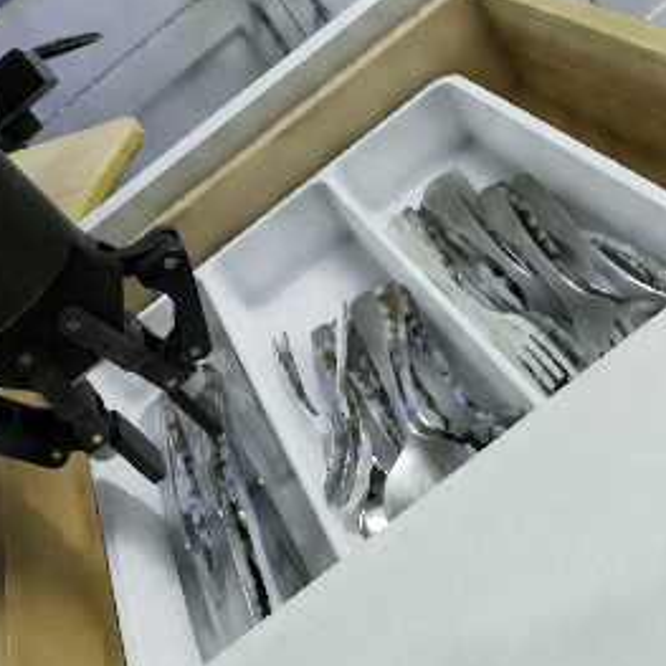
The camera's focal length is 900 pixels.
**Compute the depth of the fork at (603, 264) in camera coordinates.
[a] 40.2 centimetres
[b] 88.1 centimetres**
[a] 40.2 centimetres

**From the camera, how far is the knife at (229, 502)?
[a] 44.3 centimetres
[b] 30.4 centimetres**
[a] 44.3 centimetres

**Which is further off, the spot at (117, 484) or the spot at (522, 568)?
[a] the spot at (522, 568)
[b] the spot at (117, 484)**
[b] the spot at (117, 484)

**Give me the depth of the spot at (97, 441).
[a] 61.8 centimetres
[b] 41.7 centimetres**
[b] 41.7 centimetres

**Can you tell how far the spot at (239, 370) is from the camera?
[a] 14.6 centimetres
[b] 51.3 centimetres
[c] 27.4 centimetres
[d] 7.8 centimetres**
[b] 51.3 centimetres

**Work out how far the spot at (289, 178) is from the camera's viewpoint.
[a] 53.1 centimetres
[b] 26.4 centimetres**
[a] 53.1 centimetres

